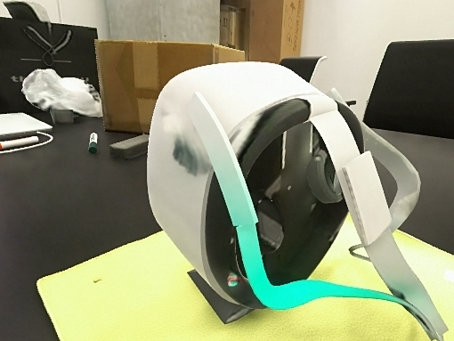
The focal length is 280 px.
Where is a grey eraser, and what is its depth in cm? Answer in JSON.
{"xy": [141, 148], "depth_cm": 65.6}
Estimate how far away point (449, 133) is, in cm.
119.3
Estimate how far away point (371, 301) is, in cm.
26.2
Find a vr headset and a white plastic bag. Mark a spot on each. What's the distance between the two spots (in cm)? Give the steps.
Vr headset: at (218, 158), depth: about 16.3 cm
White plastic bag: at (78, 100), depth: about 95.5 cm
Difference across the image: about 56.9 cm
Depth difference = 95.5 - 16.3 = 79.2 cm
Distance = sqrt(difference across the image^2 + depth difference^2) = sqrt(56.9^2 + 79.2^2) = 97.5 cm
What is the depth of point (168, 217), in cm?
21.4
